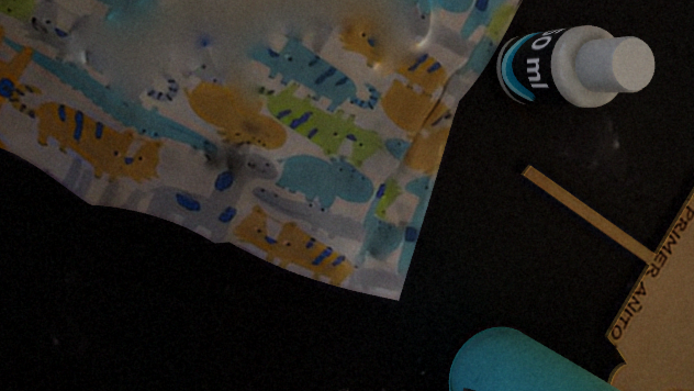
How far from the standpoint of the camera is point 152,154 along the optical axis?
28.2 centimetres

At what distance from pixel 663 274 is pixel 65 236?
31.5 cm

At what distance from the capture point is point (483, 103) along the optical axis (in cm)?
31.9

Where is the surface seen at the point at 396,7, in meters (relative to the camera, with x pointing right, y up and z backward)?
(0.024, 0.089, -0.299)

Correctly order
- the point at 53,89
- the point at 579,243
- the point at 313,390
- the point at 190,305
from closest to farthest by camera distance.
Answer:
the point at 53,89 → the point at 190,305 → the point at 313,390 → the point at 579,243

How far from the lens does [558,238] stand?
342 mm

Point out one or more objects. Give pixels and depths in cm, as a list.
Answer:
- small bottle (532, 73): 28.3 cm

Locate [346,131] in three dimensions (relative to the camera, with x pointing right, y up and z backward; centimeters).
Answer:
(0.0, 3.1, -30.1)

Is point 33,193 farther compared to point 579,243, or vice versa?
point 579,243

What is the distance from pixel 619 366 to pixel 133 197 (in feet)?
0.92

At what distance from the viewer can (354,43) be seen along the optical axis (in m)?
0.30

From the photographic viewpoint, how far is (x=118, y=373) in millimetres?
296

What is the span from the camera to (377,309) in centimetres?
32.2

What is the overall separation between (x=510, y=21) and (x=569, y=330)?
17.3 cm

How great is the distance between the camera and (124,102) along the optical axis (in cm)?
27.7

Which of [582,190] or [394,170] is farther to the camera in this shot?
[582,190]

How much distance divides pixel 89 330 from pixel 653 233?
0.988 feet

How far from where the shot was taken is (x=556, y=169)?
1.099 ft
